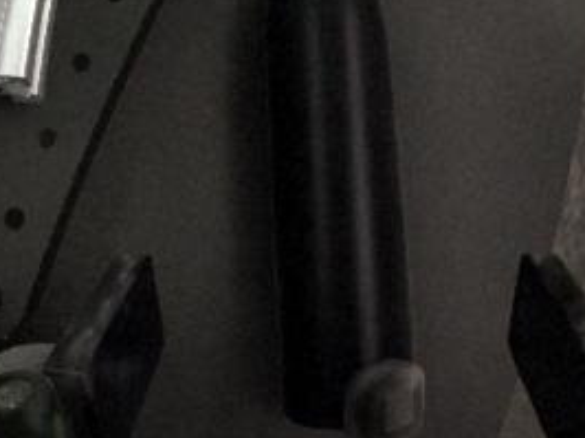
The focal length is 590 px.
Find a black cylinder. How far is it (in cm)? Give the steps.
Location: (341, 296)
Edge pixels: (270, 192), (402, 186)
Apparent size = sqrt((402 - 270)**2 + (192 - 186)**2) = 132 px
Real size ~ 3.7 cm
Depth = focal length * real size / apparent size = 590 * 3.7 / 132 = 16.5 cm
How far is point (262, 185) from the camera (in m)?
0.190
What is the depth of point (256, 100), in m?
0.195
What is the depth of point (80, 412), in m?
0.073
